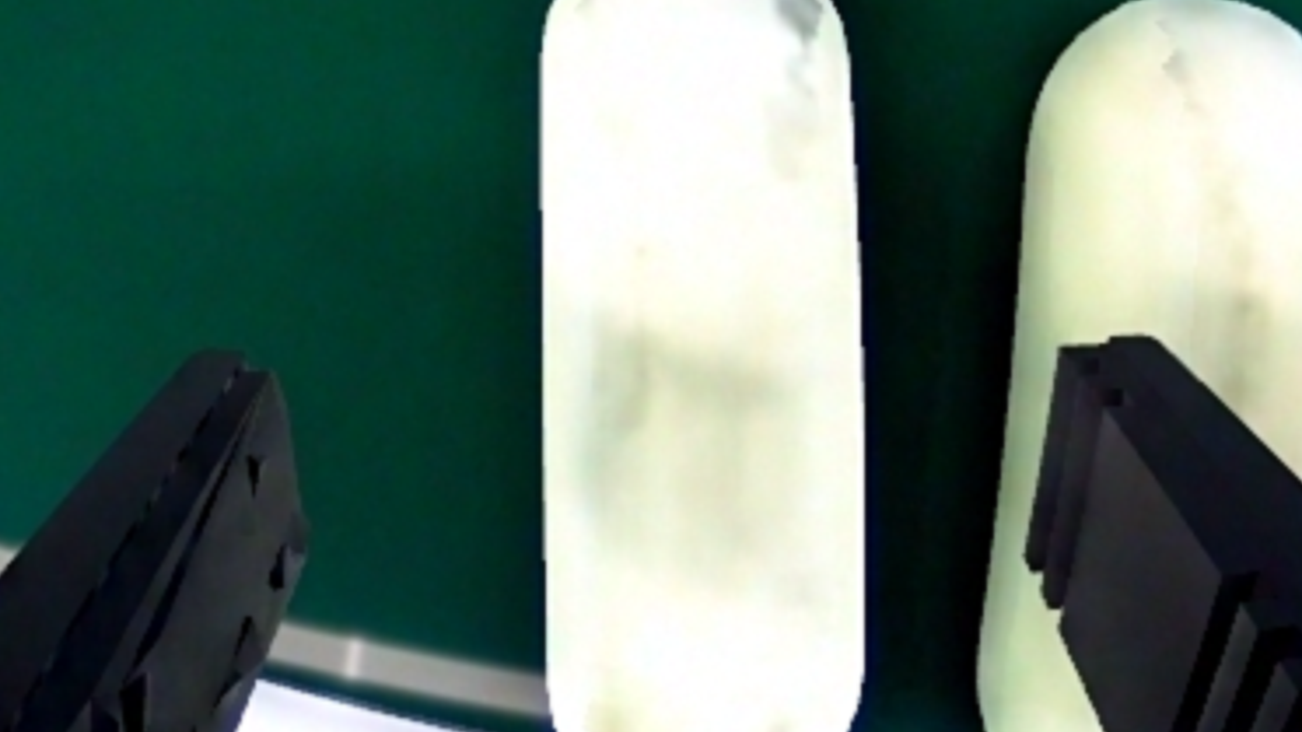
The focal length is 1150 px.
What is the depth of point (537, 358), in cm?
13.6
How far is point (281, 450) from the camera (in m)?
0.068
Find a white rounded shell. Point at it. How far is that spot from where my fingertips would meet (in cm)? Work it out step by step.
Where the fingertips would meet: at (680, 464), depth ≈ 7.1 cm
White rounded shell: at (743, 246), depth ≈ 9.2 cm
Forward = object depth - fingertip depth = 9.2 - 7.1 = 2.1 cm
Right of the fingertips ≈ 0.7 cm
Down from the fingertips ≈ -1.4 cm
Distance = √(forward² + right² + down²) = √(2.1² + 0.7² + (-1.4)²) = 2.6 cm
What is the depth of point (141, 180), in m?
0.140
